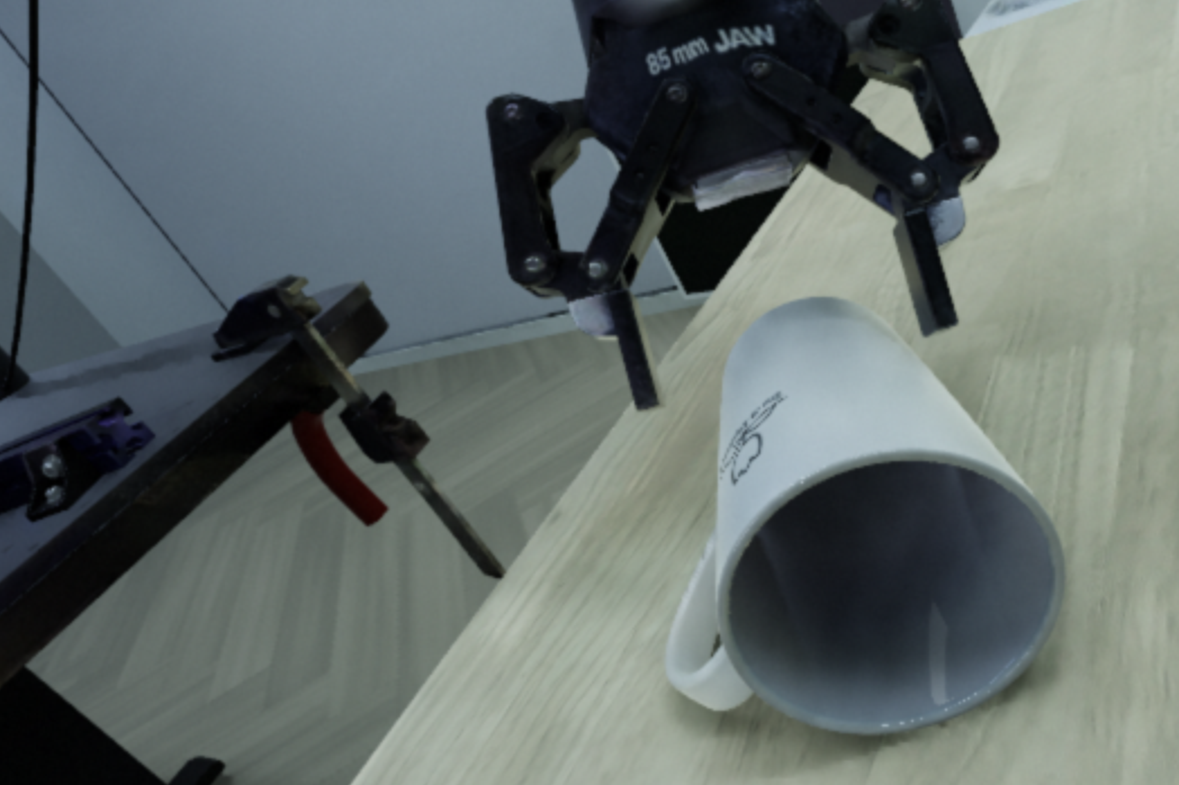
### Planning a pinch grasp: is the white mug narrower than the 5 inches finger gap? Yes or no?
yes

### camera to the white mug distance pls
It's about 13 inches away.

